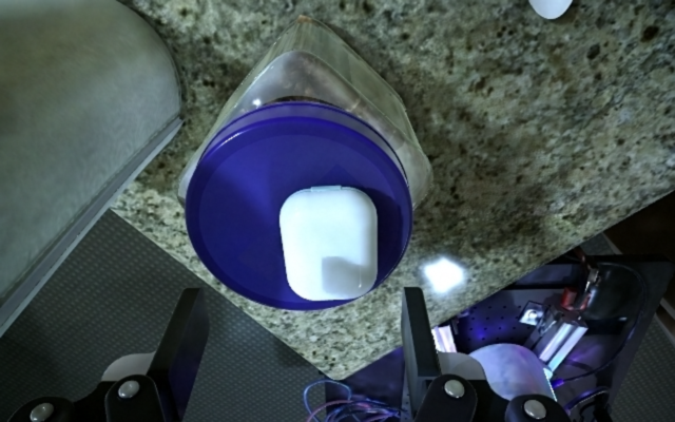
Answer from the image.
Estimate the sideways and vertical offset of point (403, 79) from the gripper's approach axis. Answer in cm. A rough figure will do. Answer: Aligning the claw with point (403, 79) in gripper coordinates takes 6 cm right and 2 cm up.
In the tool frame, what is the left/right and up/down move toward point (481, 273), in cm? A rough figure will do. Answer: The in-plane displacement from the gripper axis to point (481, 273) amounts to 16 cm right and 18 cm down.
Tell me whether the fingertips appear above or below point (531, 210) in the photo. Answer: In the photo, the fingertips are below point (531, 210).
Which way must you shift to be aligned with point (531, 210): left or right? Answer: Point (531, 210)? right.
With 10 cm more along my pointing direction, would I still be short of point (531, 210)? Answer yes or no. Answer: Yes
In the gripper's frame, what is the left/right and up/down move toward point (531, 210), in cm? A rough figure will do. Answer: It's 19 cm right and 10 cm down in the gripper's frame.
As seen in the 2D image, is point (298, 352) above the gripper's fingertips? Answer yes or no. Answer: No.
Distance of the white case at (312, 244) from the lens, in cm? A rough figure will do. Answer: 20 cm.
